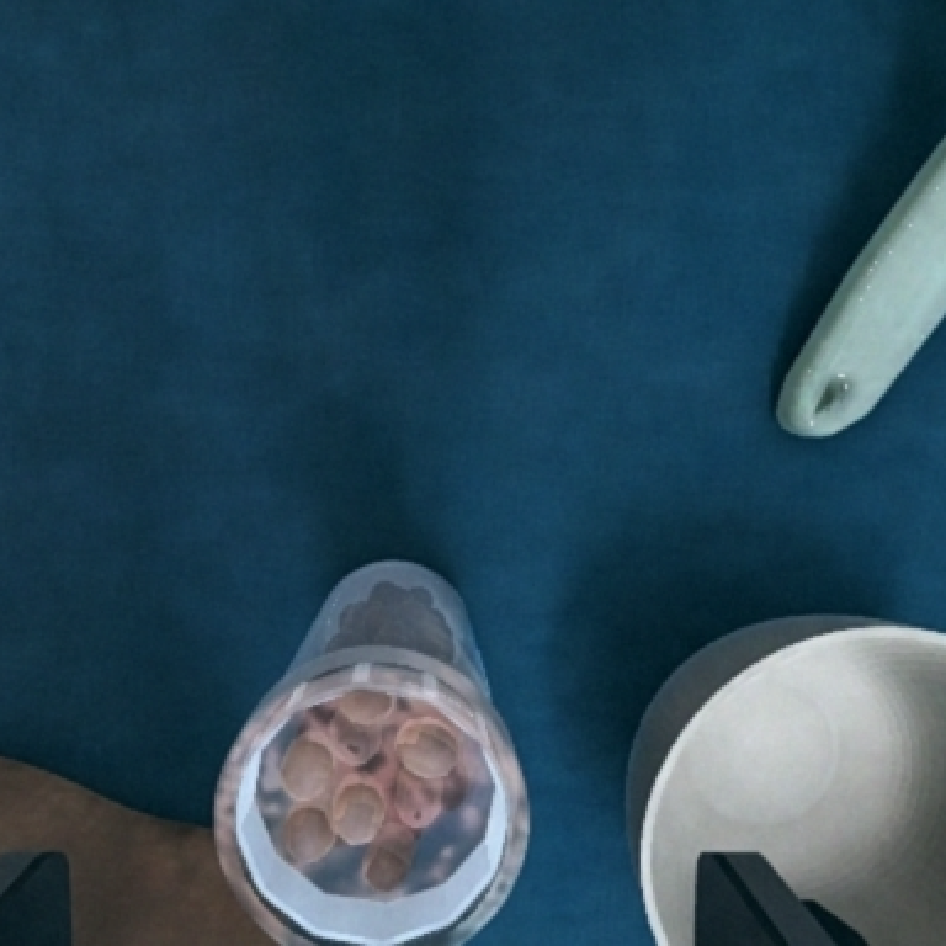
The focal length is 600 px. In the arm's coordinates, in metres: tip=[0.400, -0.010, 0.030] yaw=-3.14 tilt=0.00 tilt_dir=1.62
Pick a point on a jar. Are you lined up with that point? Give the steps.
Jar: pixel (341, 848)
Where the gripper would land: (393, 769)
Error right in the picture ≈ -0.010 m
Error up in the picture ≈ -0.016 m
Picture right, in the arm's axes = (cos(yaw), sin(yaw)) = (cos(-3.14), sin(-3.14)) = (-1.000, -0.002)
Picture up, in the arm's axes = (-sin(yaw), cos(yaw)) = (0.002, -1.000)
Move = error right × picture right + error up × picture up = -0.010 × (-1.000, -0.002) + (-0.016) × (0.002, -1.000) = (0.010, 0.016) m
Target = tip + move = (0.400, -0.010) + (0.010, 0.016) = (0.410, 0.006) m
Length of the move = √(0.010² + 0.016²) = 0.019 m
Lined up (within 0.02 m)? 0.019 < 0.02, so yes
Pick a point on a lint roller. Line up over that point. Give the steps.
Lint roller: pixel (816, 397)
Where the gripper would land: (393, 769)
Error right in the picture ≈ 0.132 m
Error up in the picture ≈ 0.077 m
Picture right, in the arm's axes = (cos(yaw), sin(yaw)) = (cos(-3.14), sin(-3.14)) = (-1.000, -0.002)
Picture up, in the arm's axes = (-sin(yaw), cos(yaw)) = (0.002, -1.000)
Move = error right × picture right + error up × picture up = 0.132 × (-1.000, -0.002) + 0.077 × (0.002, -1.000) = (-0.132, -0.077) m
Target = tip + move = (0.400, -0.010) + (-0.132, -0.077) = (0.268, -0.087) m
Length of the move = √((-0.132)² + (-0.077)²) = 0.153 m
Lined up already (within 0.02 m)? 0.153 ≥ 0.02, so no
